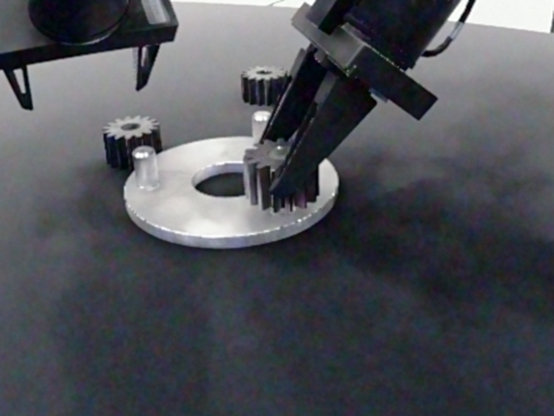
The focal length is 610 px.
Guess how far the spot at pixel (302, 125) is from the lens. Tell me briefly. Depth: 30 cm.
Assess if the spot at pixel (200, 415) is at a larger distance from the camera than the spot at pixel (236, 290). No
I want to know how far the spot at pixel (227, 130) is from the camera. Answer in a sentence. That's 48 cm.
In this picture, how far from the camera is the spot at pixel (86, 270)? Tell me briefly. Close to 32 cm.
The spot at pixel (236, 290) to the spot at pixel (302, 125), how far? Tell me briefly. roughly 9 cm
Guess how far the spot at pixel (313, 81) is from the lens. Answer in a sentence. I'd say 34 cm.
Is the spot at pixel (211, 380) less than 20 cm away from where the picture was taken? No
